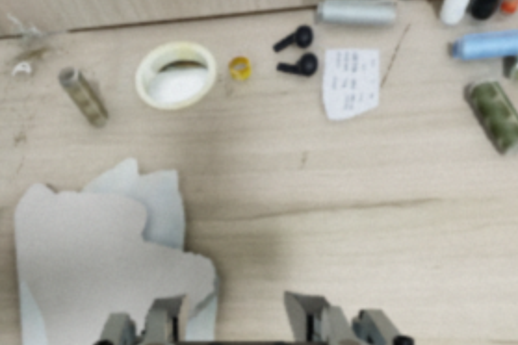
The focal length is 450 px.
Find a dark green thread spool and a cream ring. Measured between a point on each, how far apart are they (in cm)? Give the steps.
Dark green thread spool: pixel (505, 119), depth ~ 30.8 cm
Cream ring: pixel (190, 51), depth ~ 40.9 cm
Offset across the image ~ 23.5 cm
Depth offset = 40.9 - 30.8 = 10.1 cm
Straight-line distance = sqrt(offset across the image**2 + depth offset**2) = sqrt(23.5**2 + 10.1**2) = 25.6 cm
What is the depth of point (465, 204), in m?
0.312
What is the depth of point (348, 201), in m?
0.329
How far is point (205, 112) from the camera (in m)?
0.379
